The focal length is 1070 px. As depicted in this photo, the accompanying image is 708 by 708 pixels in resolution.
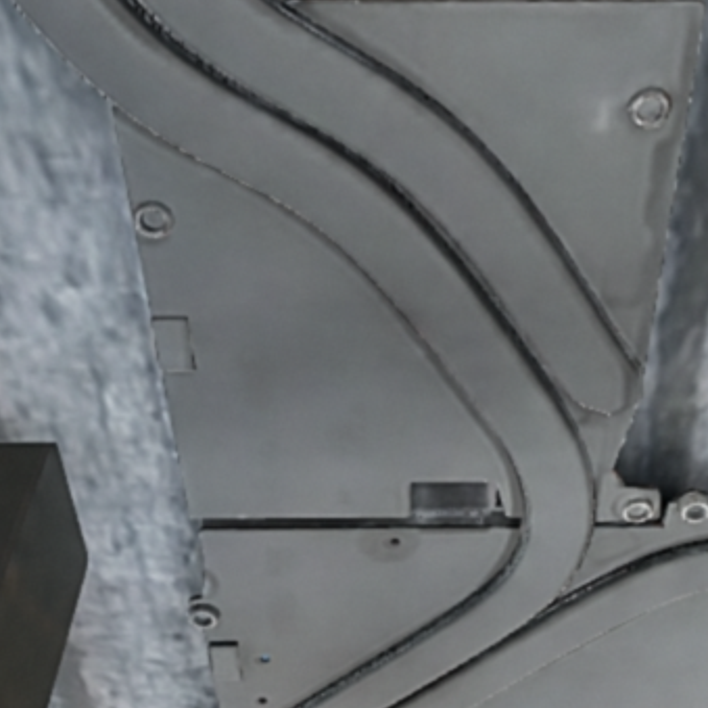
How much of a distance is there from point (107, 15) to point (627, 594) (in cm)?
11.6

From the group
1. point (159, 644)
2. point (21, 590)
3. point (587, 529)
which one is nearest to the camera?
point (21, 590)

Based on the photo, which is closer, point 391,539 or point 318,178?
point 318,178

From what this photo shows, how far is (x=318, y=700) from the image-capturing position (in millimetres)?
191

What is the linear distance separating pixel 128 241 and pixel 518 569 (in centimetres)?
7.7

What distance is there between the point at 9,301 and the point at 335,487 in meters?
0.053

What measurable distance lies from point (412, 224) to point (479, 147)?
0.013 m

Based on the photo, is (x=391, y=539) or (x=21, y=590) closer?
(x=21, y=590)

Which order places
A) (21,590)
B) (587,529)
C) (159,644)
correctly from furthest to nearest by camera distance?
(159,644) > (587,529) > (21,590)

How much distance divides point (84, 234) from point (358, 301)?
0.039 m

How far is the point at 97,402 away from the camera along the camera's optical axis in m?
0.165

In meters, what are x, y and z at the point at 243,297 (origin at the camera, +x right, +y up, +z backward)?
(-0.014, 0.007, -0.139)

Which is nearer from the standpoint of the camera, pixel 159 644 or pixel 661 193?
pixel 661 193

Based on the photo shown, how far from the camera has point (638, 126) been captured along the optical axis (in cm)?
12.1

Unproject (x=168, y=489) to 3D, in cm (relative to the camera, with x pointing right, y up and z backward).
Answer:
(-3.0, -2.2, -17.6)

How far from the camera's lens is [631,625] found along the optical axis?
0.585 ft

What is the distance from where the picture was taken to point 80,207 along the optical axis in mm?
143

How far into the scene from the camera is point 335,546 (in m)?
0.168

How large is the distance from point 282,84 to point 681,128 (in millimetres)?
46

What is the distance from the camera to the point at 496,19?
4.51 inches

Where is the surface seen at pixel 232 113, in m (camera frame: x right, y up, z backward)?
(-0.014, 0.027, -0.121)

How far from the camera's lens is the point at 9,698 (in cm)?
11.5

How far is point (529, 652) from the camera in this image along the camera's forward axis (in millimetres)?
180
